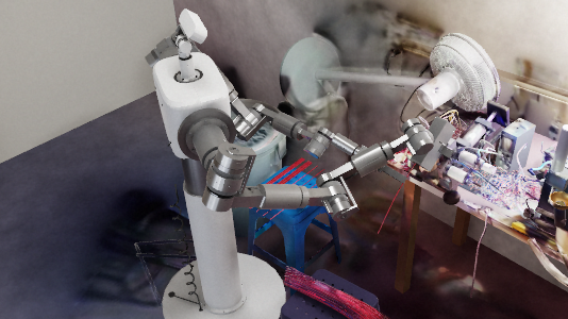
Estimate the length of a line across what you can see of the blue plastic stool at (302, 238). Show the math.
Real span ≈ 42.7 cm
Edge pixels: (247, 241), (339, 237)
Span in the image = √((339 − 247)² + (241 − 237)²) = 92 px
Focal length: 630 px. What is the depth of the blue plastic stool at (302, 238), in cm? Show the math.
Depth = focal length × real span / span in the image = 630 × 42.7 / 92 = 292.4 cm
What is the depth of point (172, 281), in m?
2.682
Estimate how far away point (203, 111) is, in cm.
181.0
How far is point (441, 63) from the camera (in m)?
2.478
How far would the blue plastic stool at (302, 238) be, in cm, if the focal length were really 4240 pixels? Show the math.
Depth = focal length × real span / span in the image = 4240 × 42.7 / 92 = 1967.9 cm
